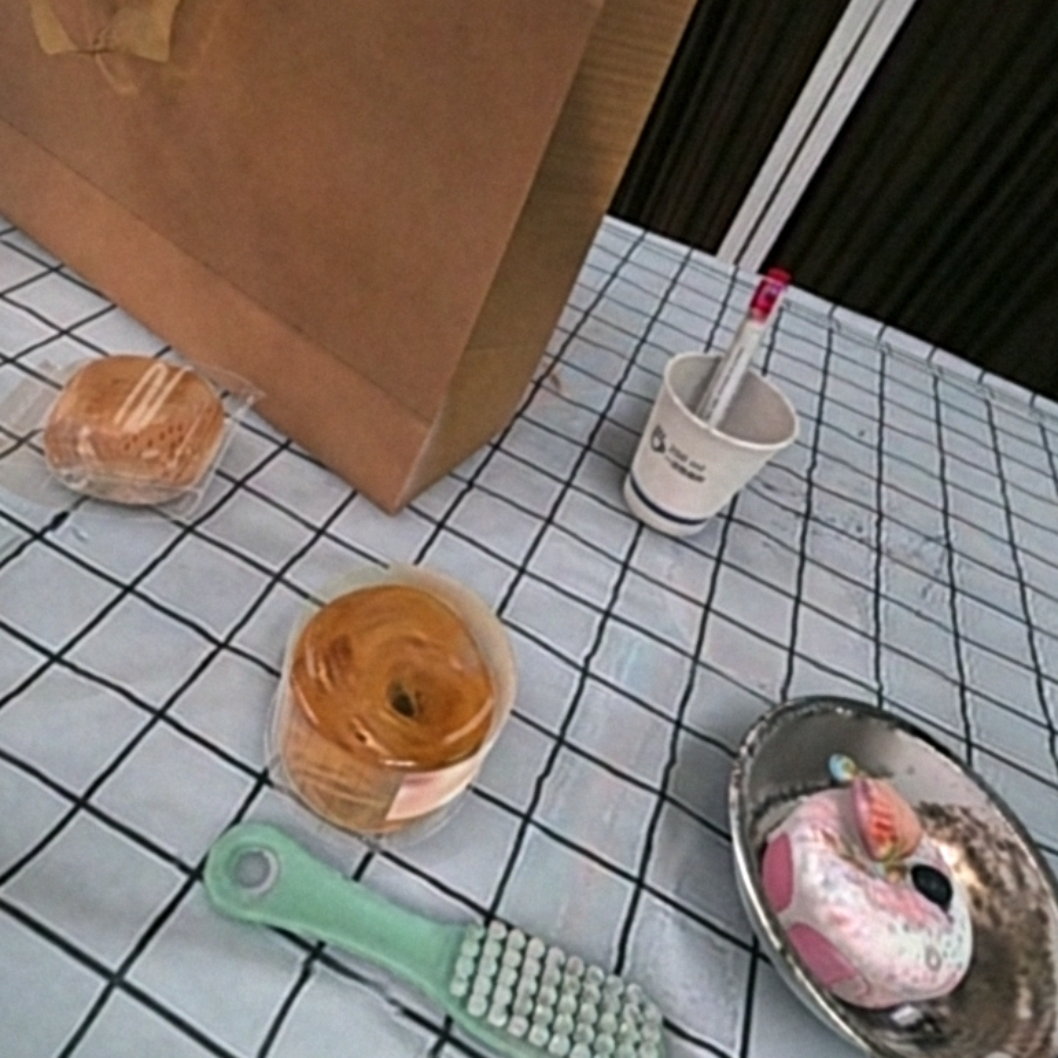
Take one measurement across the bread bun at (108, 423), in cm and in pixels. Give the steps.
Physical size ~ 7.6 cm
Edges: (95, 515), (118, 354)
Size in pixels = sqrt((118 - 95)**2 + (515 - 354)**2) = 163 px
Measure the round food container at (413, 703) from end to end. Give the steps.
Physical size ~ 9.4 cm
Edges: (368, 834), (422, 565)
Size in pixels = sqrt((422 - 368)**2 + (834 - 565)**2) = 274 px
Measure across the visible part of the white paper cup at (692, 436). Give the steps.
Physical size ~ 6.5 cm
Edges: (657, 398), (740, 487)
Size in pixels = sqrt((740 - 657)**2 + (487 - 398)**2) = 122 px
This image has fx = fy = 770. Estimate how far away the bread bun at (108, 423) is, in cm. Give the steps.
Distance = focal length * physical size / size in pixels = 770 * 7.6 / 163 = 35.9 cm
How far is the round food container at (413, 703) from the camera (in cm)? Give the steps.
Distance = focal length * physical size / size in pixels = 770 * 9.4 / 274 = 26.4 cm
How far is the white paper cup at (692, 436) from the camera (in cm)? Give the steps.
Distance = focal length * physical size / size in pixels = 770 * 6.5 / 122 = 41.0 cm
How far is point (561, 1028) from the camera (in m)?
0.243
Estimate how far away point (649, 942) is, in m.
0.284
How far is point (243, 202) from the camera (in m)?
0.370
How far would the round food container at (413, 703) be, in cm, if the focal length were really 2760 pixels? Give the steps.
Distance = focal length * physical size / size in pixels = 2760 * 9.4 / 274 = 94.7 cm
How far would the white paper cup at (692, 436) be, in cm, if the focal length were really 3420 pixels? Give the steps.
Distance = focal length * physical size / size in pixels = 3420 * 6.5 / 122 = 182.2 cm
